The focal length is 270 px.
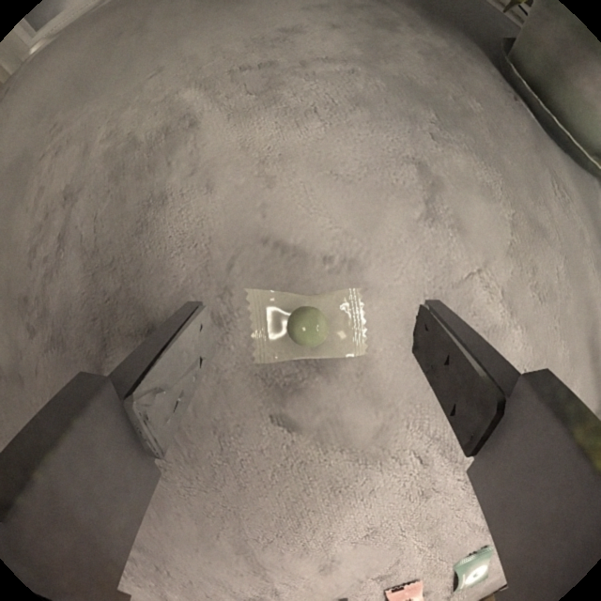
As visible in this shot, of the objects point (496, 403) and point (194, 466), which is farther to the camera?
point (194, 466)

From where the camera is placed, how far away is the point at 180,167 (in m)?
0.116

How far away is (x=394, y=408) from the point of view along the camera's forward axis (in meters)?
0.102

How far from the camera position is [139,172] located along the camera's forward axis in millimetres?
117

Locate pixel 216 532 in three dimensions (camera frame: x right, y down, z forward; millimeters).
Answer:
(-42, 117, 98)

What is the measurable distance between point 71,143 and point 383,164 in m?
0.210

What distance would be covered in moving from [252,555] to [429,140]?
23.4 cm

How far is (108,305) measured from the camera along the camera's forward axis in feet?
0.362

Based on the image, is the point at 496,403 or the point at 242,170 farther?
the point at 242,170

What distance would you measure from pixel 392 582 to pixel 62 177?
0.328 metres

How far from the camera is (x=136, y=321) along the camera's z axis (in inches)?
4.29

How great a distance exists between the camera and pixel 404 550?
93 millimetres

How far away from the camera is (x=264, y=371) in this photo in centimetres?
10.5

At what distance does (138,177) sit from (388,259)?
0.131 metres

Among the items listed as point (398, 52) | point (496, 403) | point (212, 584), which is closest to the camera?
point (496, 403)

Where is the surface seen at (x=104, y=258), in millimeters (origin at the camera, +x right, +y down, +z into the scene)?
(-99, -21, 113)

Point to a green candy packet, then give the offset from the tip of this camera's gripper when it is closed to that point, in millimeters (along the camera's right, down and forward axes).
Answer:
(473, 556), offset (100, 146, 15)

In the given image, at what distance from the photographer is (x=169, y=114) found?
12.0cm
